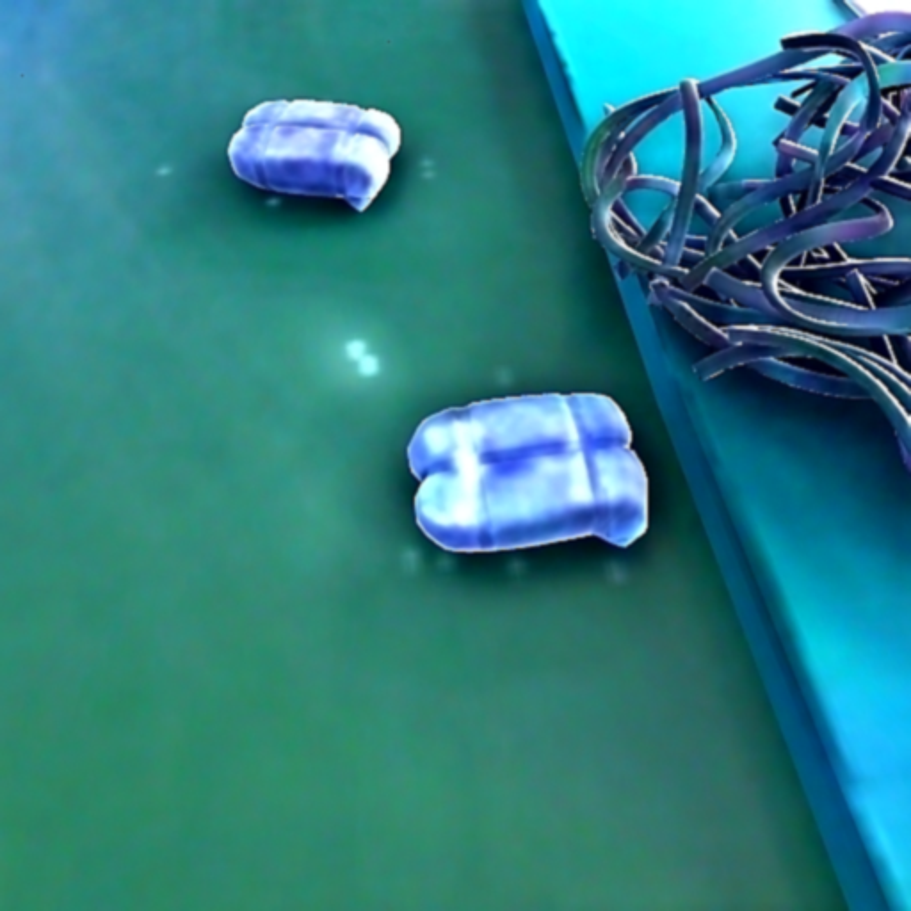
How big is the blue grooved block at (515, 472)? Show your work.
True size ~ 4.9 cm
Edges: (415, 476), (642, 467)
Apparent size = sqrt((642 - 415)**2 + (476 - 467)**2) = 227 px
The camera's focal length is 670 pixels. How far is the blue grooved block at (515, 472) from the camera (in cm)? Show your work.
Distance from the camera = focal length * true size / apparent size = 670 * 4.9 / 227 = 14.5 cm
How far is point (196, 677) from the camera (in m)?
0.135
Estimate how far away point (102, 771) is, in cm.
12.6
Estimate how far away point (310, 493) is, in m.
0.156
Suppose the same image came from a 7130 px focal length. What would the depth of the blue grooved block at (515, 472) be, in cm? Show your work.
Distance from the camera = focal length * true size / apparent size = 7130 * 4.9 / 227 = 153.9 cm
